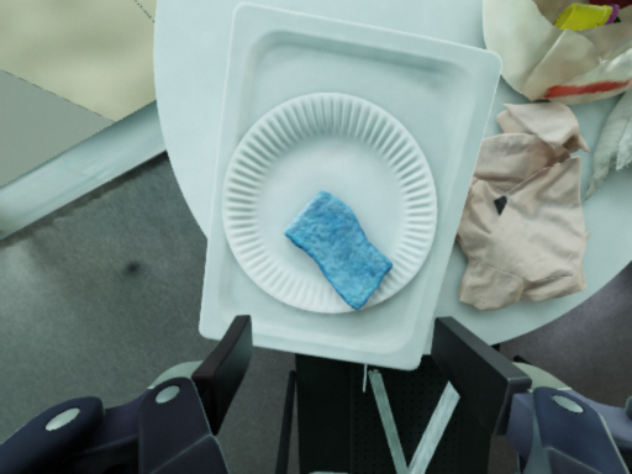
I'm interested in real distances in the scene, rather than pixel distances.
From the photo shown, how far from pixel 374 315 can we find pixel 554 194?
399 mm

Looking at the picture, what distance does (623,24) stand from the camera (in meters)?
0.28

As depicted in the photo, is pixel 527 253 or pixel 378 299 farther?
pixel 527 253

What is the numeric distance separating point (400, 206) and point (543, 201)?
0.34 meters

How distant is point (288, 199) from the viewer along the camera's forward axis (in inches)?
8.53

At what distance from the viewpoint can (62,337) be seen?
1199mm

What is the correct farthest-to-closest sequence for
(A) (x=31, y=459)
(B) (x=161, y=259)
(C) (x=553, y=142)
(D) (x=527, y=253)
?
(B) (x=161, y=259), (D) (x=527, y=253), (C) (x=553, y=142), (A) (x=31, y=459)

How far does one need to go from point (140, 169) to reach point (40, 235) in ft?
2.26

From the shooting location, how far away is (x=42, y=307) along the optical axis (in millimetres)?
1173

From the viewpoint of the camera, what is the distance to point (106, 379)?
1.24 m

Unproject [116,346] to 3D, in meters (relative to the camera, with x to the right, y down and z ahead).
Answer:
(-1.200, 0.657, 1.210)

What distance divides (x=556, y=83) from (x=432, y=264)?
14.22 inches

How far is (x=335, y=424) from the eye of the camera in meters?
0.57

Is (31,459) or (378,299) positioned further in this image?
(378,299)

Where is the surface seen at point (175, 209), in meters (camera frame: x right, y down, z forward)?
(-0.773, -0.153, 1.109)

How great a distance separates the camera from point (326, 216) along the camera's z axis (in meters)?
0.20

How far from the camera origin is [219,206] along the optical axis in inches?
8.40
